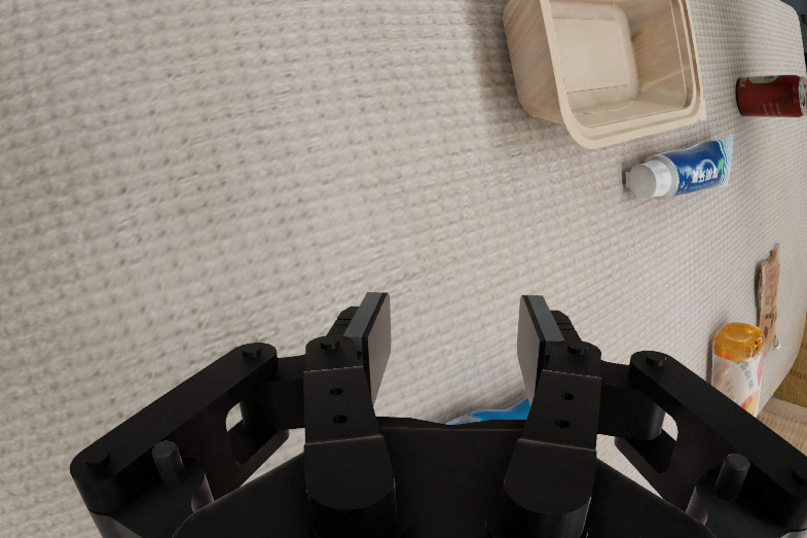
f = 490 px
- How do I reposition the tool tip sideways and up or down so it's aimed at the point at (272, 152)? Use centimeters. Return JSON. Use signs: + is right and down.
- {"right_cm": -8.9, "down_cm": -5.2}
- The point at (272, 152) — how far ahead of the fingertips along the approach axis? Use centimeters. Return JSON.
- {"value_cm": 8.6}
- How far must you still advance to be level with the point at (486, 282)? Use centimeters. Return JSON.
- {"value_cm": 15.5}
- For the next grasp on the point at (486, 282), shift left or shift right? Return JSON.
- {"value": "right"}
